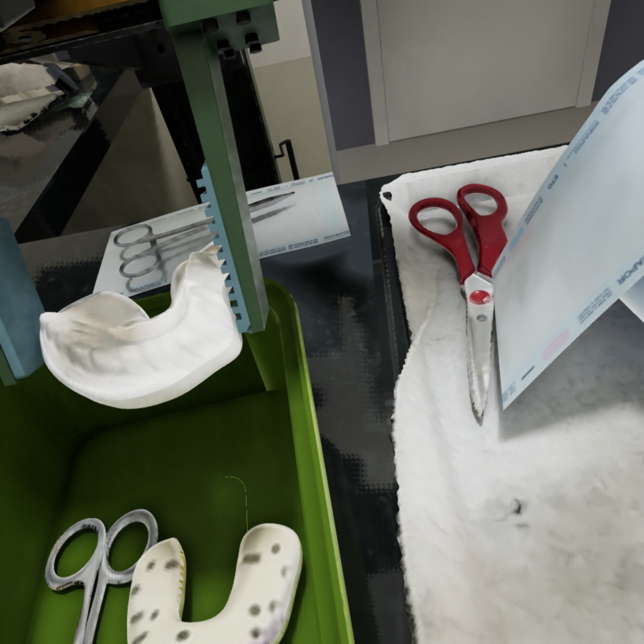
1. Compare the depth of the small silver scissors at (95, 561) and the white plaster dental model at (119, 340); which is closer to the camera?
the white plaster dental model
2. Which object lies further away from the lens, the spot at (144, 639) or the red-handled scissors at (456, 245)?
the red-handled scissors at (456, 245)
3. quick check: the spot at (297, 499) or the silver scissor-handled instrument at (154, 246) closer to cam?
the spot at (297, 499)
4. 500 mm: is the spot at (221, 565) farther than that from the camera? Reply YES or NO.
NO
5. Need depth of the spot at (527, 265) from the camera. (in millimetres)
around 264 mm
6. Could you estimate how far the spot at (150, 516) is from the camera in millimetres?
around 229 mm
